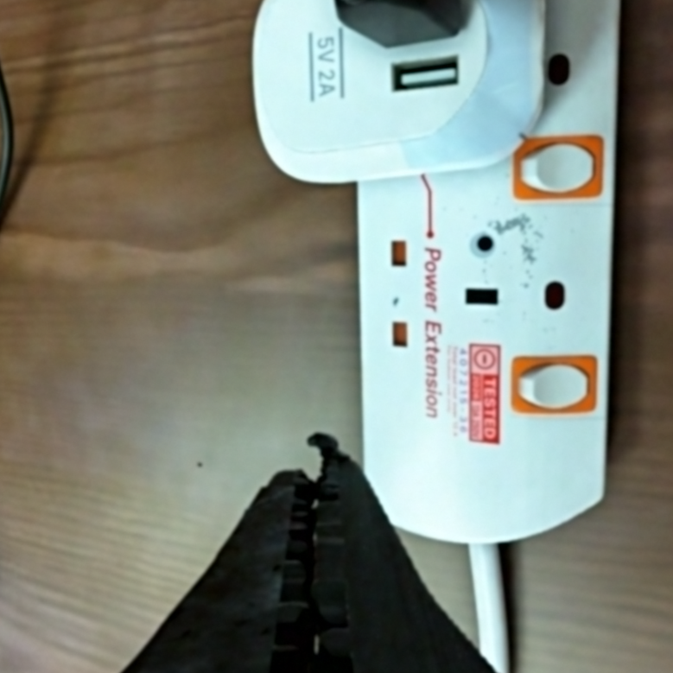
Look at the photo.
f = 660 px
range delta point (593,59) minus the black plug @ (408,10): 1.8 in
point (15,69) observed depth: 9.9 in
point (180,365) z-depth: 9.7 in
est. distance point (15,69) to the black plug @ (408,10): 8.0 in
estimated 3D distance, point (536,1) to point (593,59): 1.3 in
